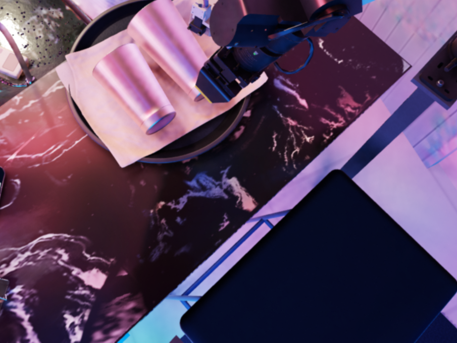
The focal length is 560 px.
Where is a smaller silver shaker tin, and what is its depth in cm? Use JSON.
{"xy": [133, 71], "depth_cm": 88.9}
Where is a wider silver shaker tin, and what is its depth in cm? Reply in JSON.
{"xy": [180, 56], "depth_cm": 91.2}
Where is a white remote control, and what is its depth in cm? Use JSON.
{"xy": [0, 63], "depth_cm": 105.3}
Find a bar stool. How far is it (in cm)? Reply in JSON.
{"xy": [291, 272], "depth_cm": 117.3}
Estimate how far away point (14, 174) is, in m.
0.899
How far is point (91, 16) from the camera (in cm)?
112.8
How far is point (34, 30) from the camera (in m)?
1.109
